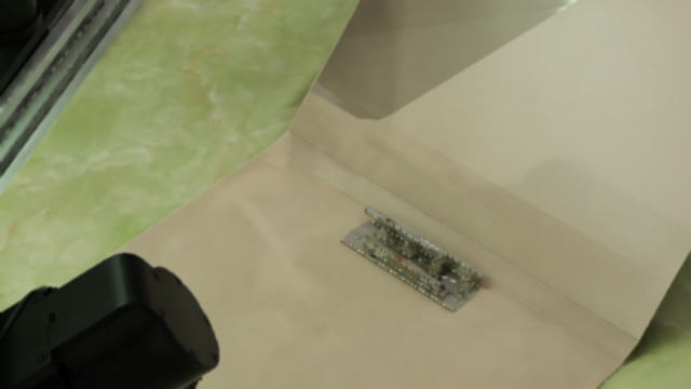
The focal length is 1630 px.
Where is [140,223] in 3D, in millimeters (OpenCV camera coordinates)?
(-139, 19, 1110)

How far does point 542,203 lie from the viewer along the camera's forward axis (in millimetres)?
1057

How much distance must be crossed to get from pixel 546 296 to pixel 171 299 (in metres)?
0.34

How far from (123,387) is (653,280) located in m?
0.39

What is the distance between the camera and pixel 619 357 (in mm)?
1005

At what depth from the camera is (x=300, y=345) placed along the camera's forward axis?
1.02m

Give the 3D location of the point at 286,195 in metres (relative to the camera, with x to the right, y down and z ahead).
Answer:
(-0.041, 0.000, 1.126)

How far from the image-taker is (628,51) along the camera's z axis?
1052mm

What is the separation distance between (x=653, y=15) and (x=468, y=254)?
0.642 ft

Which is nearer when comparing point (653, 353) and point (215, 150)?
point (653, 353)

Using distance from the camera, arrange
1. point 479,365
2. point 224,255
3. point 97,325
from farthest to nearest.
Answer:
point 224,255 → point 479,365 → point 97,325

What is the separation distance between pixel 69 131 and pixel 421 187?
0.877ft

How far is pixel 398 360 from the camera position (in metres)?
1.01

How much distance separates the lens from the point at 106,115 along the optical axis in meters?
1.20

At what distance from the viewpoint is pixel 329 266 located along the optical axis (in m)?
1.07

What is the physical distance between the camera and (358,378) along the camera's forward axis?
3.278 feet

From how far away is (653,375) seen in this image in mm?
997

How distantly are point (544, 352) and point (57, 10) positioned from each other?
50.5cm

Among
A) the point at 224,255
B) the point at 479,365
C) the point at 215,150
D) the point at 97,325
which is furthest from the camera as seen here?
the point at 215,150

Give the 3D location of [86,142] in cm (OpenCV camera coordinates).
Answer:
(-18.6, -3.8, 117.5)

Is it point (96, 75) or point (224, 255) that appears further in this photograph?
point (96, 75)

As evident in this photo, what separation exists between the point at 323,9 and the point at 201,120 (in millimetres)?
162
